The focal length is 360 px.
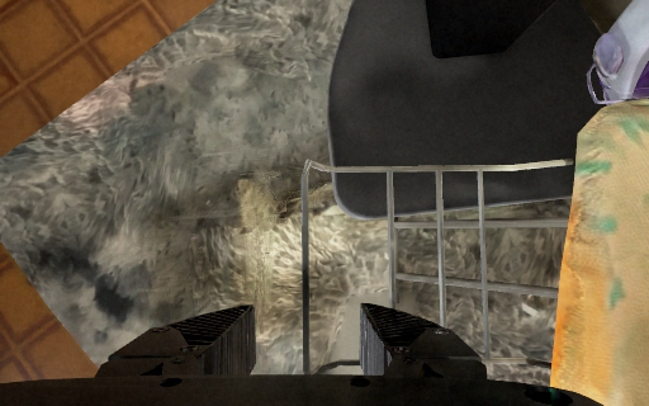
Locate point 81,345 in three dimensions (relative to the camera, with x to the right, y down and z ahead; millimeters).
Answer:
(-628, 369, 941)

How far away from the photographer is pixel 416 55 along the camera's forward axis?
707 millimetres

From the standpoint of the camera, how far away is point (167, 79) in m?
0.98

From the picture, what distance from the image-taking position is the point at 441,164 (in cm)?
69.3

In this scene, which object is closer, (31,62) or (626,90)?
(626,90)

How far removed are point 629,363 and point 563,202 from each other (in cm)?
90.2

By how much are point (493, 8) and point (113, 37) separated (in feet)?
3.21

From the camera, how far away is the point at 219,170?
964 millimetres

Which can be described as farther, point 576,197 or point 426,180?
point 426,180

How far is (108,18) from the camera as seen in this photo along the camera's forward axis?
3.337 ft

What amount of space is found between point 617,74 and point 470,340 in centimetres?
83.7

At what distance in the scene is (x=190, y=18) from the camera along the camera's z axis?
3.340ft

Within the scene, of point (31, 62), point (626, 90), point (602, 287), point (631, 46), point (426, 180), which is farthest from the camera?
point (31, 62)

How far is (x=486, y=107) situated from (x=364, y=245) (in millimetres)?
440

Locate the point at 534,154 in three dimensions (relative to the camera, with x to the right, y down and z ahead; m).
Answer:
(0.401, -0.093, 0.695)

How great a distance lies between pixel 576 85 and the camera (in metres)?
0.70

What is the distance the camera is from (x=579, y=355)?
199 millimetres

